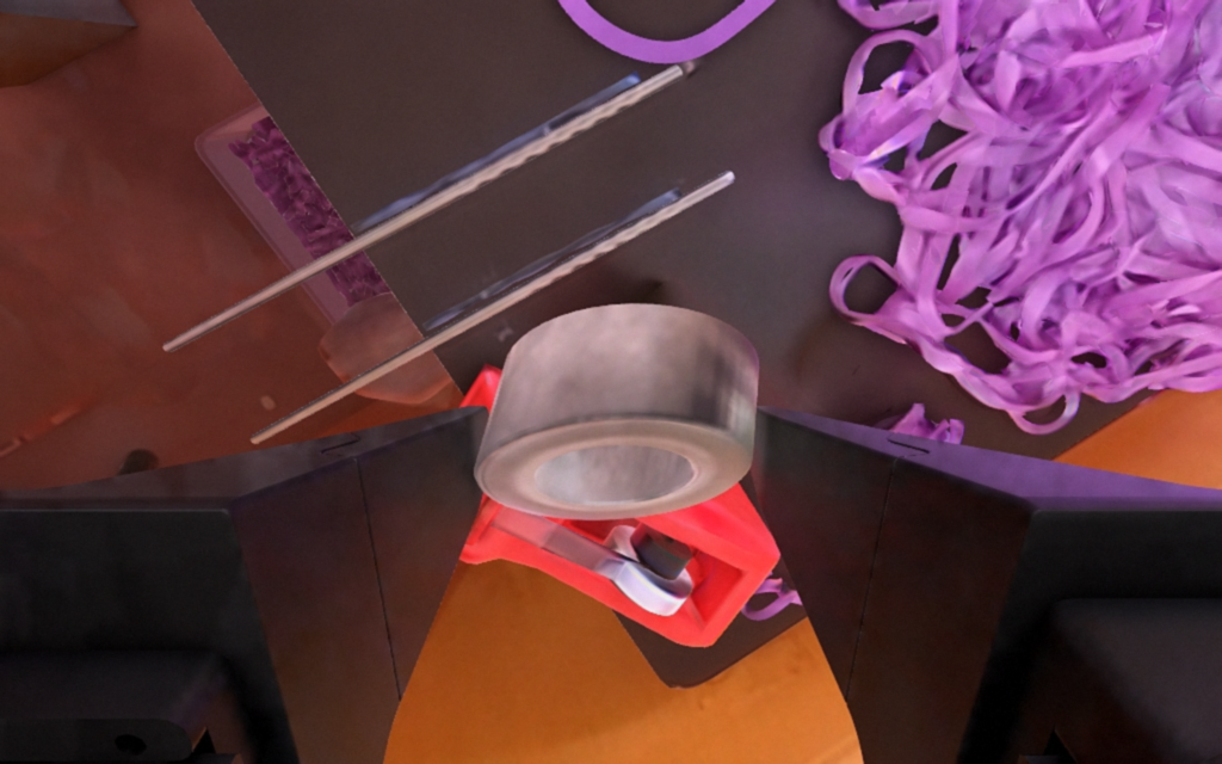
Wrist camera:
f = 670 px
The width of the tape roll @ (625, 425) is 4.3 cm.
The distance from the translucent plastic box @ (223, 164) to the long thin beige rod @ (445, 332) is 66.1 cm.
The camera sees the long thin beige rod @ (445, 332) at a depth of 27.6 cm.
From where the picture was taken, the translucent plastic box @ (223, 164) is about 77.0 cm away.
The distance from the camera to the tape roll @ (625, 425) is 9.8 cm.
